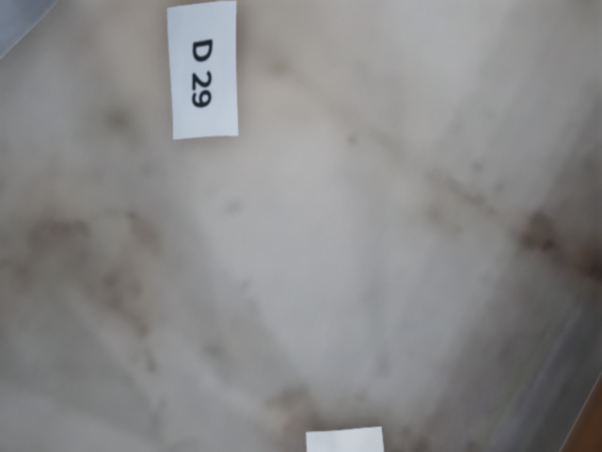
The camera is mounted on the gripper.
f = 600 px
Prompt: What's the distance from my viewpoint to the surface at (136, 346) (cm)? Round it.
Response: 17

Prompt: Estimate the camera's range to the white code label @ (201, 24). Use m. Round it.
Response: 0.17

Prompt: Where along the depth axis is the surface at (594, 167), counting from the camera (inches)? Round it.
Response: 7

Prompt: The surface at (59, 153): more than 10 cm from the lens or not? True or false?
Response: True.

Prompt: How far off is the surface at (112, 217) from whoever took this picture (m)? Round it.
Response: 0.17

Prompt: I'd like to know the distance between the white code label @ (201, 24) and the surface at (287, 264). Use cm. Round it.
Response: 7

